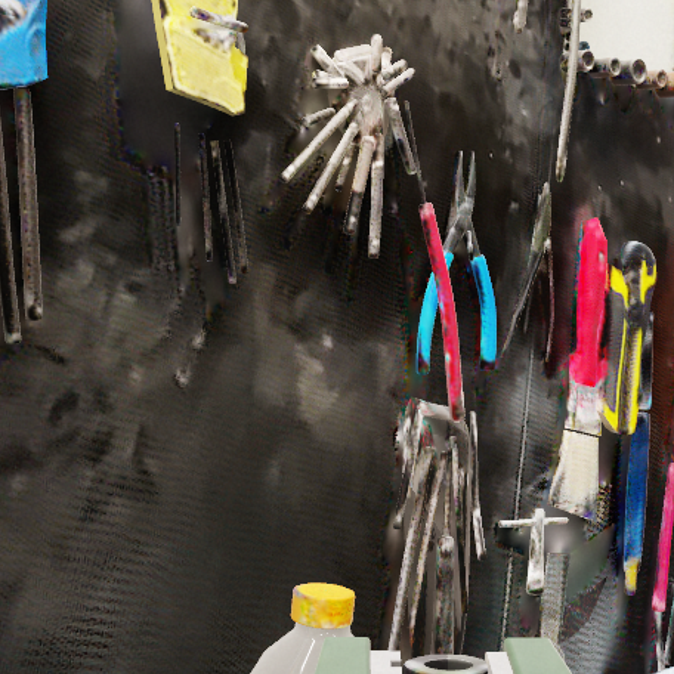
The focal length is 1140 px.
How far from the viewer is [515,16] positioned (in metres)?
0.715

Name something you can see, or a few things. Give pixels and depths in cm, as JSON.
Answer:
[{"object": "red handled paint brush", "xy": [575, 398], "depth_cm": 78.4}]

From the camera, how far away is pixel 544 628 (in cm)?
80.2

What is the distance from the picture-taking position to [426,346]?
715mm

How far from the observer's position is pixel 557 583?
0.808 metres

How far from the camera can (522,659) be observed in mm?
108

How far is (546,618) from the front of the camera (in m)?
0.803
